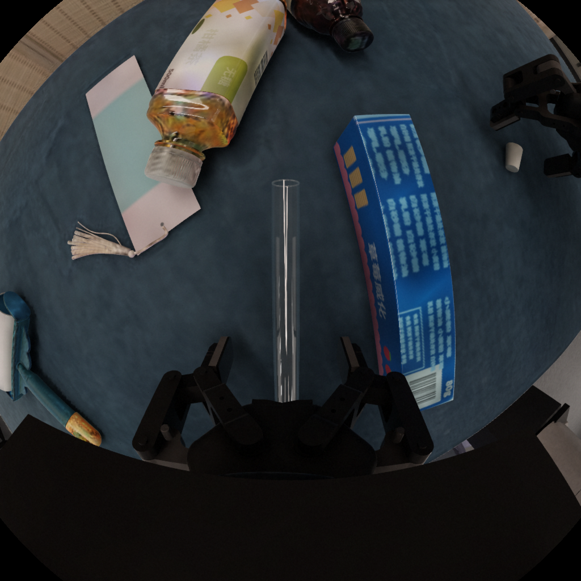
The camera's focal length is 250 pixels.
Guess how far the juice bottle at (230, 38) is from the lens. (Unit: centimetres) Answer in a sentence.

The camera sees the juice bottle at (230, 38) at a depth of 10.9 centimetres.

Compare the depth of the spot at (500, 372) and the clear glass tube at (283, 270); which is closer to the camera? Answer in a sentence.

Looking at the spot at (500, 372) and the clear glass tube at (283, 270), the camera sits closer to the clear glass tube at (283, 270).

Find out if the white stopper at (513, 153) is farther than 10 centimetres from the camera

yes

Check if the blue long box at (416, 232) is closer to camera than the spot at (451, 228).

yes

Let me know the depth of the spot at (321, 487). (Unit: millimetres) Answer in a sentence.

From where the picture was taken, the spot at (321, 487) is about 24 millimetres away.

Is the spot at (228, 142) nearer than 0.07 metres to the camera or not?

no

